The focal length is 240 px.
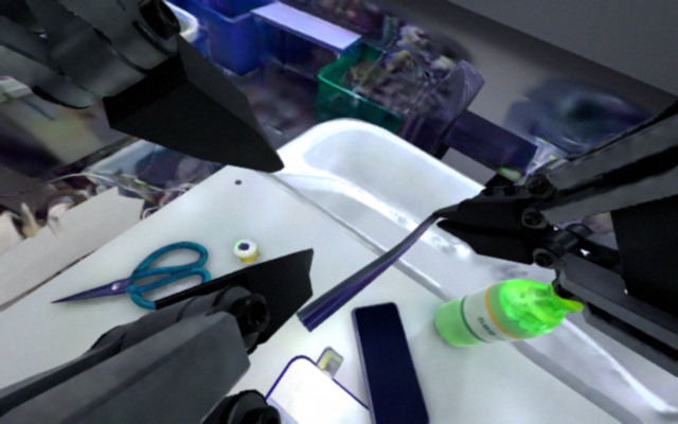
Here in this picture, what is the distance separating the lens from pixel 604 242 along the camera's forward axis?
8.9 cm

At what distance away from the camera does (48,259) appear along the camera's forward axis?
0.477m

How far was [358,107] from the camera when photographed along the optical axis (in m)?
1.408

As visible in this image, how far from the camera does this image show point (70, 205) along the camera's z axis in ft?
1.800

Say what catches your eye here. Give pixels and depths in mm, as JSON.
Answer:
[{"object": "green plastic bottle", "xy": [529, 313], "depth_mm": 253}, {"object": "yellowish thread spool", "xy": [244, 246], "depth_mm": 393}, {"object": "dark smartphone", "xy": [399, 378], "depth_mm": 343}, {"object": "long thin dark strip", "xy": [321, 305], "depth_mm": 114}, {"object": "teal handled scissors", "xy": [119, 288], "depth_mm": 348}]

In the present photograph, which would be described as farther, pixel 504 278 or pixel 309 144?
pixel 504 278

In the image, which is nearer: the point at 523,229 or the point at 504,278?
the point at 523,229

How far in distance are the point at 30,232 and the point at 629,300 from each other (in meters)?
0.848

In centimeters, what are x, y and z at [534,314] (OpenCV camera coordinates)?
(20.7, 10.8, 25.0)

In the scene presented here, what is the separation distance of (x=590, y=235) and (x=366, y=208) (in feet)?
2.309

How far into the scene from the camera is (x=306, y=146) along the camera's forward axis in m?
0.611

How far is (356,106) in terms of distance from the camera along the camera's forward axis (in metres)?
1.410

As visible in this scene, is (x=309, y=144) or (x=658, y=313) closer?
(x=658, y=313)

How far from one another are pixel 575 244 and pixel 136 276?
1.603 feet

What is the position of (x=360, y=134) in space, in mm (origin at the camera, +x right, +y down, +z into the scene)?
(64, -229, 695)

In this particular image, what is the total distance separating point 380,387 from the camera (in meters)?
0.334

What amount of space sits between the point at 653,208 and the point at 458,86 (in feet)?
5.102

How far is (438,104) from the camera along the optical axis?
1324 millimetres
